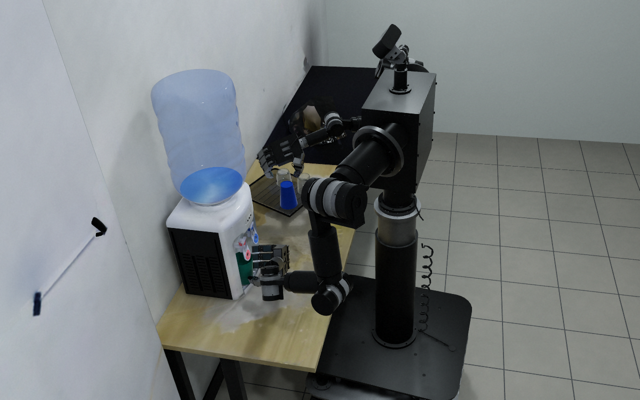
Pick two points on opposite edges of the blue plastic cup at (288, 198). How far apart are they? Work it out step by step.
True size ≈ 12.9 cm
Opposite edges: (288, 181), (288, 209)
Size in pixels = 209 - 181 = 28 px
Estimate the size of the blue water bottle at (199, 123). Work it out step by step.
True size ≈ 44.6 cm
Opposite edges: (186, 70), (220, 202)
Size in pixels = √((220 - 186)² + (202 - 70)²) = 136 px
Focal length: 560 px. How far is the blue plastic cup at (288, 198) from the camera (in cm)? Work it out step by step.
Depth = focal length · true size / size in pixels = 560 · 12.9 / 28 = 258.0 cm
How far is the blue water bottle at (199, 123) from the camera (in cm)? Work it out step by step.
Depth = focal length · true size / size in pixels = 560 · 44.6 / 136 = 183.6 cm
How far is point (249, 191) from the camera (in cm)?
207.0
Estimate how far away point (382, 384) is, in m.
2.169
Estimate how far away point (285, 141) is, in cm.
235.1
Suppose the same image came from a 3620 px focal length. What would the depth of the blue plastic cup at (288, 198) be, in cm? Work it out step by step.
Depth = focal length · true size / size in pixels = 3620 · 12.9 / 28 = 1667.8 cm
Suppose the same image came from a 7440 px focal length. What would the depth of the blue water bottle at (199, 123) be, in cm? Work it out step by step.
Depth = focal length · true size / size in pixels = 7440 · 44.6 / 136 = 2439.9 cm
